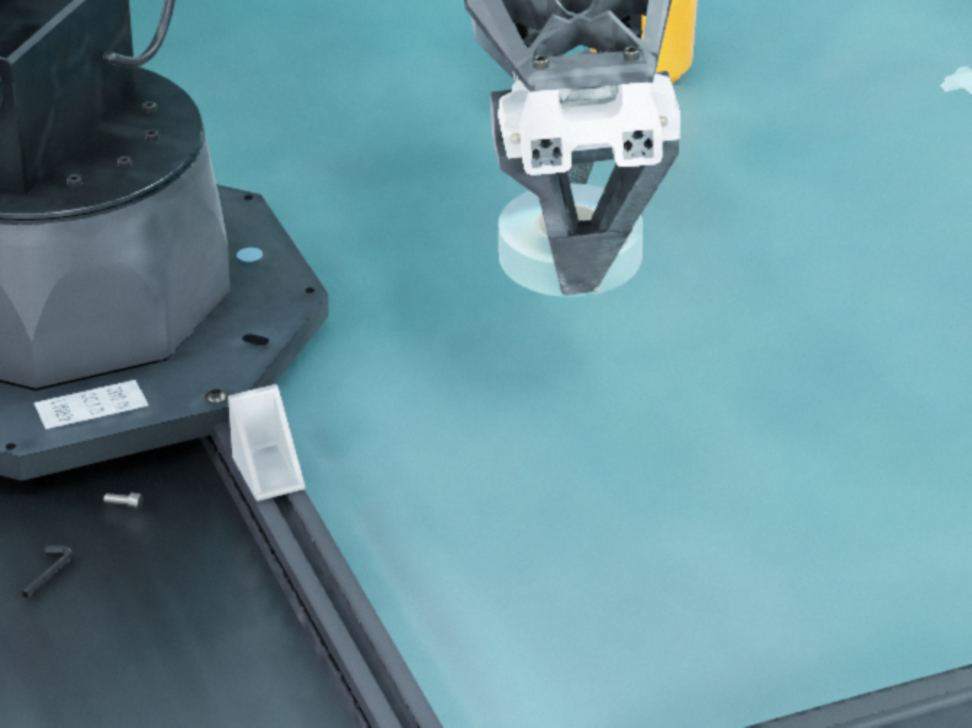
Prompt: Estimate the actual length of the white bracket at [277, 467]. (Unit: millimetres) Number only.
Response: 40

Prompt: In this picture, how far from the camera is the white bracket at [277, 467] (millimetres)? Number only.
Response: 1042

